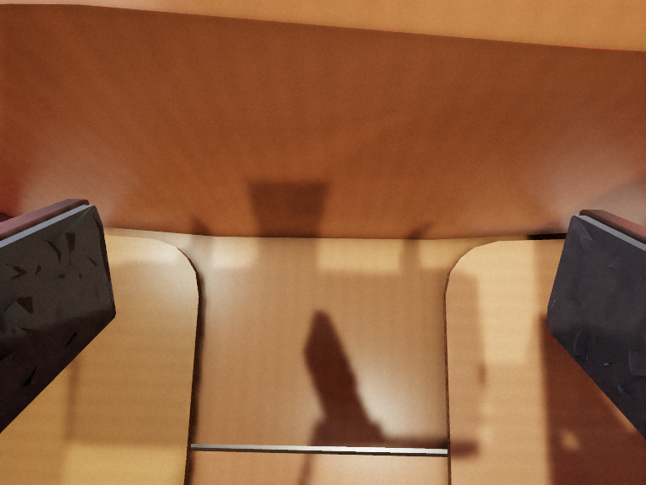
<question>What's the distance from the claw tips to the point at [78, 32], in meters? Leave out the unit.</question>
<answer>0.072</answer>
<question>Shift the hand to face the point at [505, 285]: how much over and up or down, in meters?</question>
<answer>0.078 right, 0.048 down</answer>
<question>is the point at [254, 100] left of the jaws
(yes/no)</question>
<answer>yes</answer>
<question>Vertically, in the gripper's view, how far is the point at [254, 100] from the jaws' center line, in meters?</question>
<answer>0.030 up</answer>
